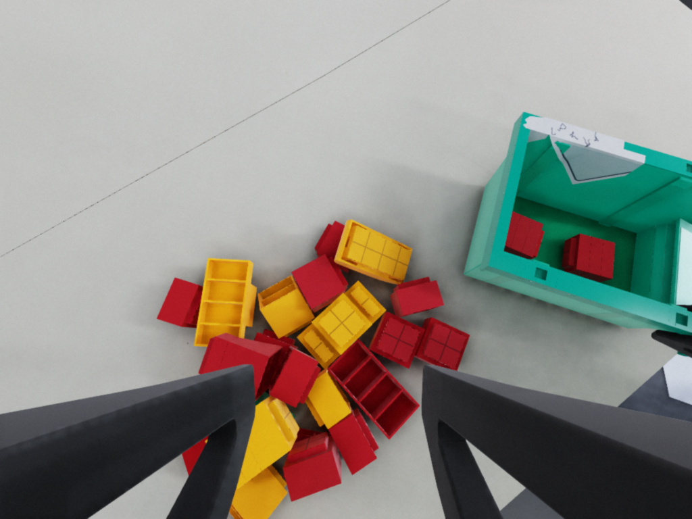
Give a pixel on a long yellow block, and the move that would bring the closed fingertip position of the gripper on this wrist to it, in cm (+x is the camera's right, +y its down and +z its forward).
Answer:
(228,305), offset (-8.6, 0.0, 16.1)

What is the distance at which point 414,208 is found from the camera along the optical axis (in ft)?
0.970

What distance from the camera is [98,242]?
28.3cm

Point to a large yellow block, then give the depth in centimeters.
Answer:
(357, 249), 23.9 centimeters

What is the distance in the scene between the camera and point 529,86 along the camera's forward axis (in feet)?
1.079

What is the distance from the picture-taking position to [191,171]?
0.300m

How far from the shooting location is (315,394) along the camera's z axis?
0.227 metres

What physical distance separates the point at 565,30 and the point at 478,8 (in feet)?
0.306

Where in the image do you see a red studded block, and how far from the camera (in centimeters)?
[389,342], 24.4 centimeters

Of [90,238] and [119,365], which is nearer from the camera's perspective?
[119,365]

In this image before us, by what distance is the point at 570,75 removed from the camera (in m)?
0.333

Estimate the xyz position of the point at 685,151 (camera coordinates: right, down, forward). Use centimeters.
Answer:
(32.4, -10.3, 31.5)

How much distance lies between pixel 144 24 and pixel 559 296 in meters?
0.462

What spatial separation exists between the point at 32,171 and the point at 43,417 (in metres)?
0.376

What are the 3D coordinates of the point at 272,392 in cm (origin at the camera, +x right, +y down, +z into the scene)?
(-4.7, 8.5, 21.0)

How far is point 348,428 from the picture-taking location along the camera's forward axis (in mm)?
223

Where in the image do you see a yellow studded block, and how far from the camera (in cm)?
(322, 334), 24.0 cm

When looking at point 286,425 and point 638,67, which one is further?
point 638,67

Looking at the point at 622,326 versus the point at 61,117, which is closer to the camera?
the point at 622,326

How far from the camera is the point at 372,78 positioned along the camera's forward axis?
327mm

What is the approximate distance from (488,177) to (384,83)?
137 millimetres

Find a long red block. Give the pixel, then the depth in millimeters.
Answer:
(354, 372), 240 millimeters
